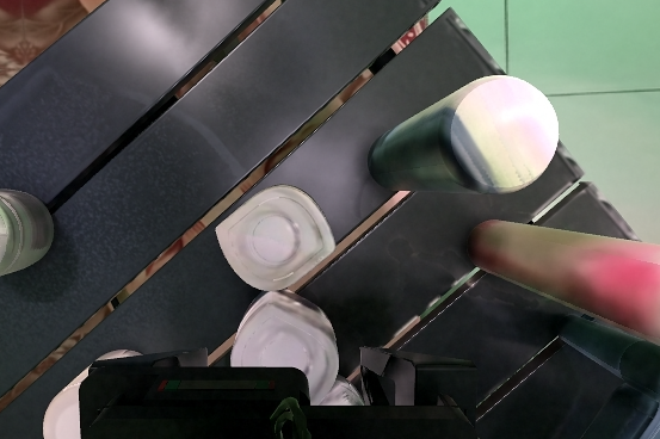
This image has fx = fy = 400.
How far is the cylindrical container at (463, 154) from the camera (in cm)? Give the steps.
Physical size ≈ 3.1 cm
Edge pixels: (463, 87), (463, 192)
Size in pixels = 192 − 87 = 105 px
Depth = focal length × physical size ÷ size in pixels = 400 × 3.1 ÷ 105 = 11.8 cm
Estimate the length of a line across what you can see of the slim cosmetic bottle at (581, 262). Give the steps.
Physical size ≈ 2.9 cm
Edge pixels: (563, 305), (594, 235)
Size in pixels = √((594 − 563)² + (305 − 235)²) = 77 px
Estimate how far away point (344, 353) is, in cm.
23.6
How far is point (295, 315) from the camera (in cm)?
19.6
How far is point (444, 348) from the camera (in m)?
0.236
